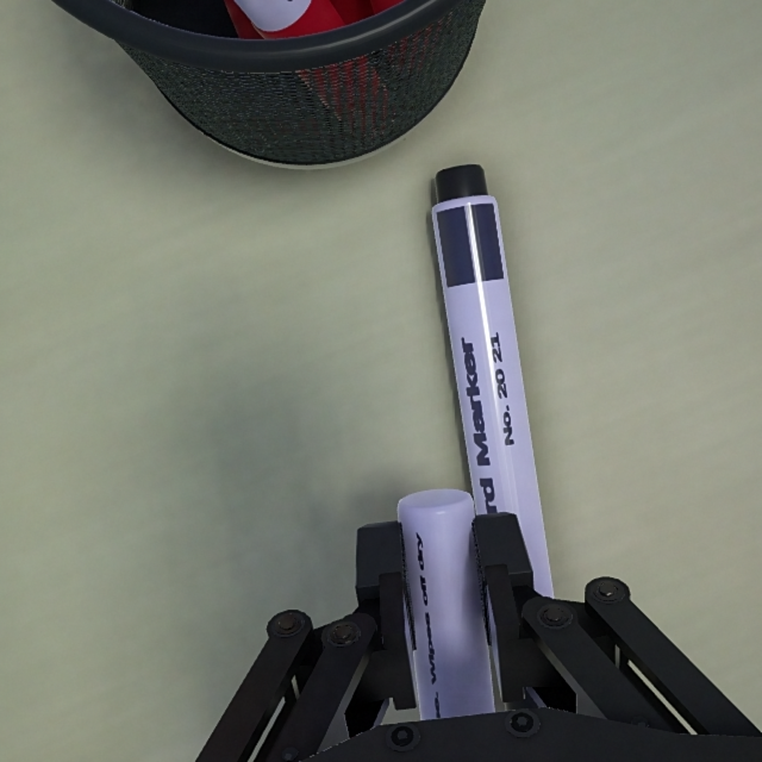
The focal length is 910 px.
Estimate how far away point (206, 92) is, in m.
0.16
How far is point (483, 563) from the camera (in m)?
0.16
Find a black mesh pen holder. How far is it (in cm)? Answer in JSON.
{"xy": [186, 37], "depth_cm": 12.5}
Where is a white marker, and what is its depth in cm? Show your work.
Position in the image: (476, 317)
Edge pixels: (457, 388), (522, 379)
Span in pixels = sqrt((522 - 457)**2 + (388 - 379)**2) = 66 px
Physical span ~ 1.6 cm
Distance = focal length * physical span / span in pixels = 910 * 1.6 / 66 = 22.1 cm
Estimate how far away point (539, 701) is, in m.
0.15
